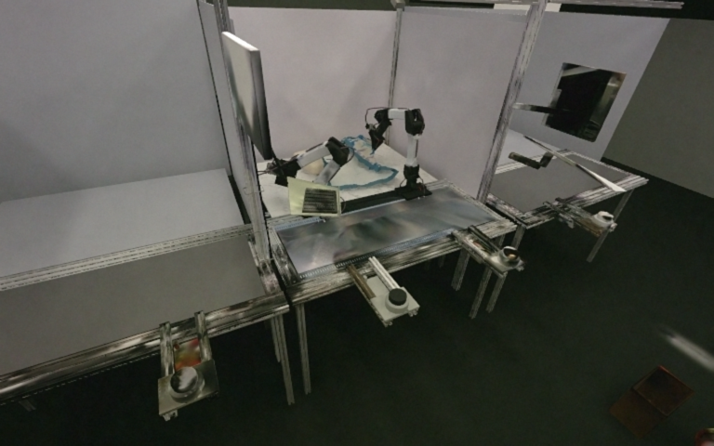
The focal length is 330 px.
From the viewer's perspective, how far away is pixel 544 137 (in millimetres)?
2807

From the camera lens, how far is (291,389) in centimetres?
160.6

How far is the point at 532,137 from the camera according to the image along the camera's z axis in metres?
2.904

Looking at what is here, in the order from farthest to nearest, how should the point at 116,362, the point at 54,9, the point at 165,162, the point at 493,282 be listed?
the point at 493,282, the point at 165,162, the point at 54,9, the point at 116,362

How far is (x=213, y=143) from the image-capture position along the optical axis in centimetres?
207.5

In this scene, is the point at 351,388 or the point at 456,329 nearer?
the point at 351,388

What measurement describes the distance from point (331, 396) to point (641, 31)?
2.912m

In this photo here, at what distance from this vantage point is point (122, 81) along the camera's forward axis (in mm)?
1713

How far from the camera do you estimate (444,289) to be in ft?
7.858

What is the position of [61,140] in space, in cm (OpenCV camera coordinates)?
(-156.5, -43.6, 173.4)

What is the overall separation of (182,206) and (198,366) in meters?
1.044

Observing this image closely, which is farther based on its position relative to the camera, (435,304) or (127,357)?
(435,304)

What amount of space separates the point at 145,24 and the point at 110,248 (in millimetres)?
1121

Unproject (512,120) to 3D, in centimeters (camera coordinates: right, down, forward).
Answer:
(144.3, -95.2, 303.1)

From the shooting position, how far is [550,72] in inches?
103.48

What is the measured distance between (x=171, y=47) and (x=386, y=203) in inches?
55.81

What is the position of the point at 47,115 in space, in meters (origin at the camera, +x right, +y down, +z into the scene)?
(-1.565, -0.544, 1.656)

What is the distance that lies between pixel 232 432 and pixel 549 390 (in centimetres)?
167.3

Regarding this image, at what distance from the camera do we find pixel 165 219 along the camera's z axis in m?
1.659

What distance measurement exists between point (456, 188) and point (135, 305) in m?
1.777

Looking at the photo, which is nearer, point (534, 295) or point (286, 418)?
point (286, 418)

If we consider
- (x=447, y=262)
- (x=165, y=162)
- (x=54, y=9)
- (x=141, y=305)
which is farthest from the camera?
(x=447, y=262)

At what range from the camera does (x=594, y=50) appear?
233.0 cm
